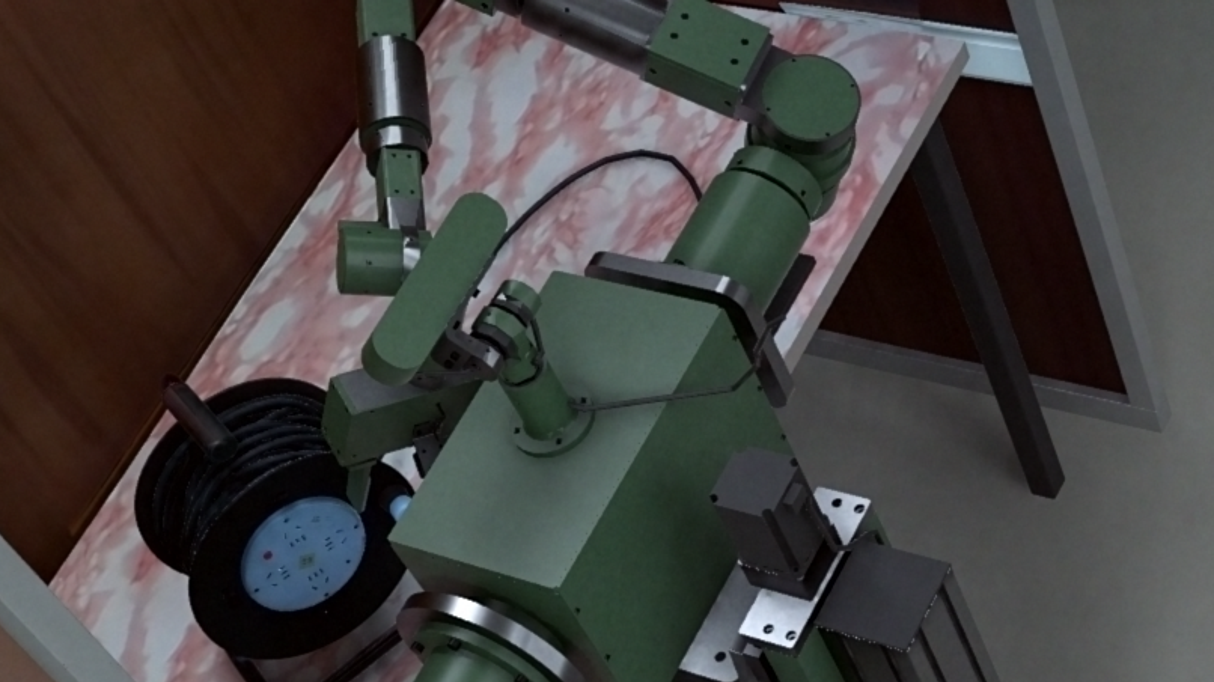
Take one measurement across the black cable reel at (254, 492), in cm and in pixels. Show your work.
True size ≈ 34.5 cm
Endpoints: (162, 376), (383, 655)
Size in the image = √((383 - 162)² + (655 - 376)²) = 356 px
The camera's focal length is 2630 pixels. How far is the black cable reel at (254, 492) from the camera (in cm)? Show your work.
Distance from the camera = focal length · true size / size in the image = 2630 · 34.5 / 356 = 254.9 cm
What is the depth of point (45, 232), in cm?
264.8
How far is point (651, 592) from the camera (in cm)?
203.2
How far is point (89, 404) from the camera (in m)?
2.754
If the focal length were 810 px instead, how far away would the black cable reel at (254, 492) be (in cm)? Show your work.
Distance from the camera = focal length · true size / size in the image = 810 · 34.5 / 356 = 78.5 cm
